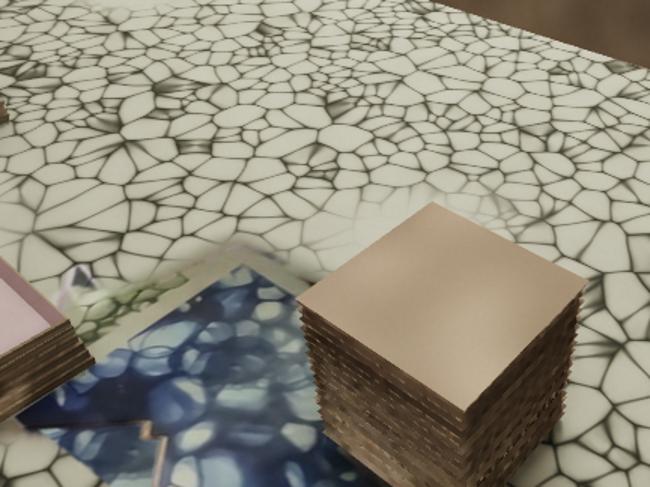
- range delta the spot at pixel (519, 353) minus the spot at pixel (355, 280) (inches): -1.8
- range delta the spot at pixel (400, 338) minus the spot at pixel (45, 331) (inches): -5.6
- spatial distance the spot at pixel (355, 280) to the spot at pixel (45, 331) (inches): 8.2
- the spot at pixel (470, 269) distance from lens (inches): 13.4
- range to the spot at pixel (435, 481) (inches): 13.3
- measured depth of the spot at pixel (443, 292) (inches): 13.1
